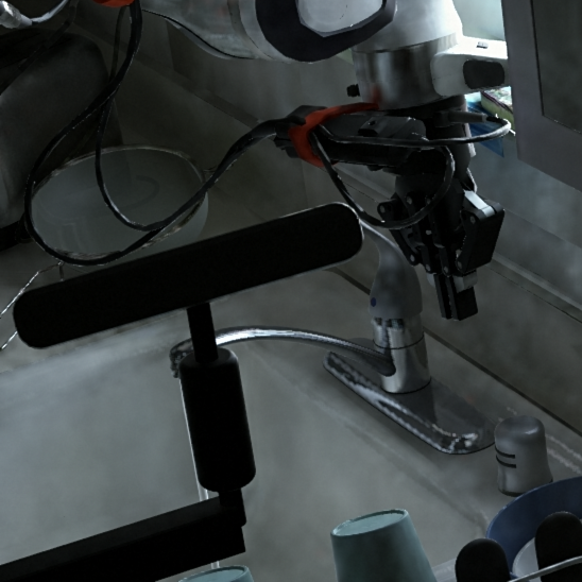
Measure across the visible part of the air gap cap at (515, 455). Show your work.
Real span ≈ 4.1 cm
Edge pixels: (496, 459), (546, 451)
Span in the image = √((546 − 496)² + (459 − 451)²) = 51 px
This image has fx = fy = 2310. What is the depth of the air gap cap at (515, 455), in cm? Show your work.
Distance = focal length × real span ÷ span in the image = 2310 × 4.1 ÷ 51 = 185.7 cm
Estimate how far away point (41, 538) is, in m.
2.217
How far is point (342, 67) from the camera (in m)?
2.245
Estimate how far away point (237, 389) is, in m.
1.149
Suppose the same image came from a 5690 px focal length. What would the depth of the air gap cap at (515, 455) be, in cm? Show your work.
Distance = focal length × real span ÷ span in the image = 5690 × 4.1 ÷ 51 = 457.4 cm
